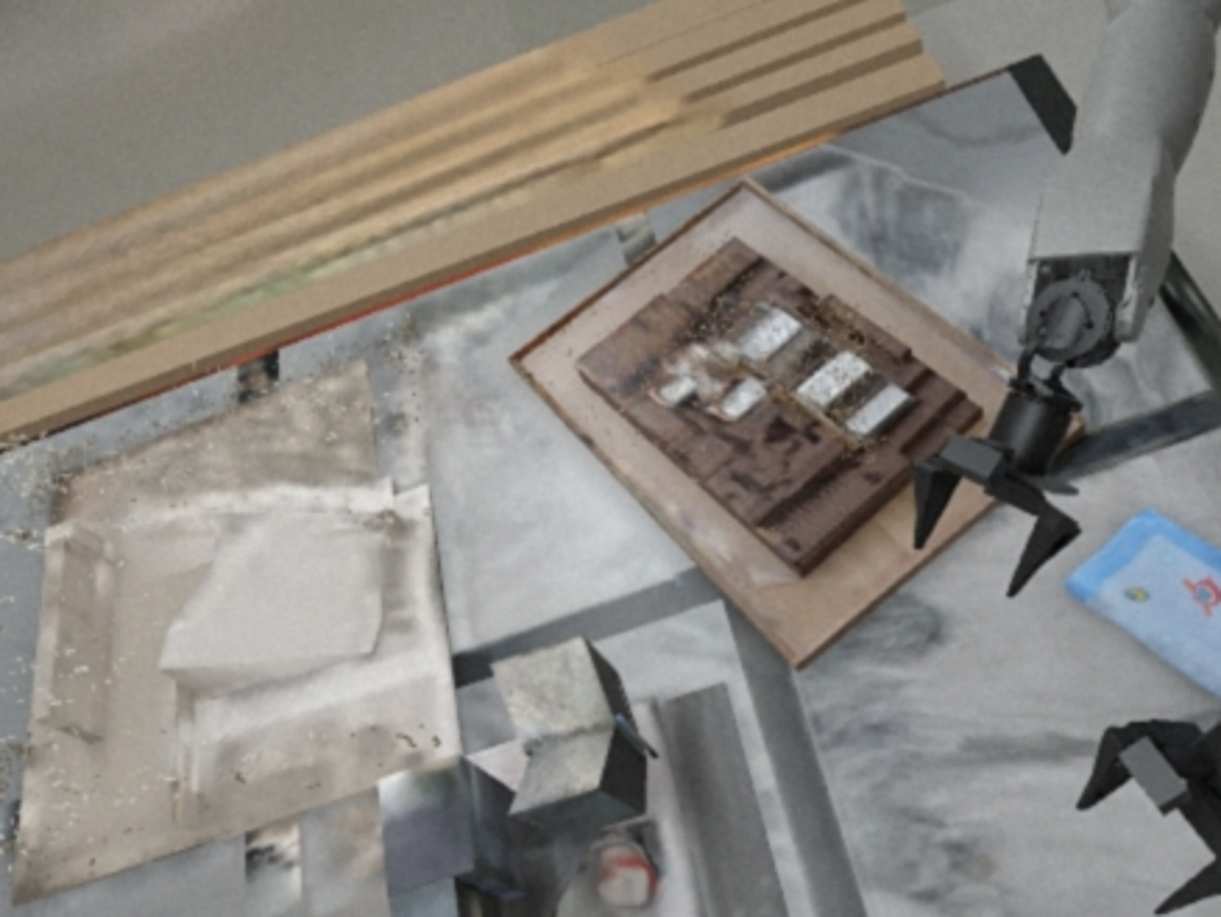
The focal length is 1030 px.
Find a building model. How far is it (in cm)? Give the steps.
Position in the image: (617, 809)
Endpoints: (390, 911), (758, 806)
Size in pixels = √((758 − 390)² + (911 − 806)²) = 383 px
True size ≈ 37.4 cm
Depth = focal length × true size ÷ size in pixels = 1030 × 37.4 ÷ 383 = 100.6 cm
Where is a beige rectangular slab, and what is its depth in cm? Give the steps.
Position in the image: (210, 675)
Endpoints: (33, 667), (439, 575)
Size in pixels = √((439 − 33)² + (667 − 575)²) = 416 px
True size ≈ 50.1 cm
Depth = focal length × true size ÷ size in pixels = 1030 × 50.1 ÷ 416 = 124.0 cm
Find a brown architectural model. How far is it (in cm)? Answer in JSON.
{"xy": [832, 489], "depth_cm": 116.7}
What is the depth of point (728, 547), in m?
1.20
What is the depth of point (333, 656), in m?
1.24
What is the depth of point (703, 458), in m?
1.22
